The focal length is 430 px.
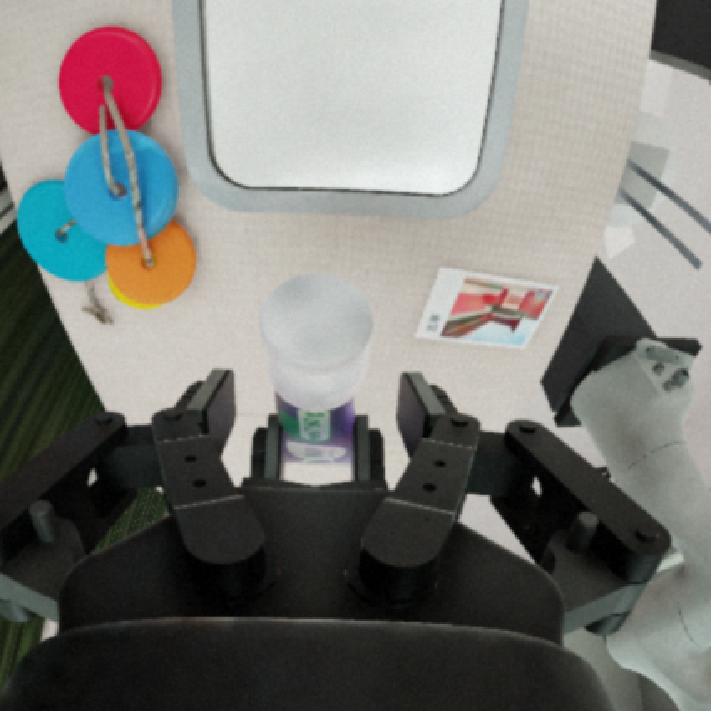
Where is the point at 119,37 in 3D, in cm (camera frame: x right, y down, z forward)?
(-17.1, -23.2, 21.7)

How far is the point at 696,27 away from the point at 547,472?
48.4 cm

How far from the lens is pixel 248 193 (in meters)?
0.172

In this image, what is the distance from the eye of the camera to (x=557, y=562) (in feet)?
0.234

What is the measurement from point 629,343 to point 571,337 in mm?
92

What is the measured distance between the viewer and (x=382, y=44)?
13.0 cm

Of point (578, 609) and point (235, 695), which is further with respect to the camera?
point (578, 609)

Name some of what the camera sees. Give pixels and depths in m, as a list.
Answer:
- blue disc [82, 171]: 0.274 m
- white bin [397, 82]: 0.142 m
- red disc [119, 46]: 0.222 m

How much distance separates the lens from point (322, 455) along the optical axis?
219 mm

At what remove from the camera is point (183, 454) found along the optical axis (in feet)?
0.269

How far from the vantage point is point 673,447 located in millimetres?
411

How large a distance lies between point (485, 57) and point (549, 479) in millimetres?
151

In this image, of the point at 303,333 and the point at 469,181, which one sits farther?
the point at 469,181

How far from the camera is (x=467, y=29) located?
0.413 feet

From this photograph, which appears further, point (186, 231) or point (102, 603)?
point (186, 231)

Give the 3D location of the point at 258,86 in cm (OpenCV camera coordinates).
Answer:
(-3.6, -10.4, 13.9)

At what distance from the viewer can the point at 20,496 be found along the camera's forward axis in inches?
2.53

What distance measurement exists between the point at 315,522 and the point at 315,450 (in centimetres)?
13.3
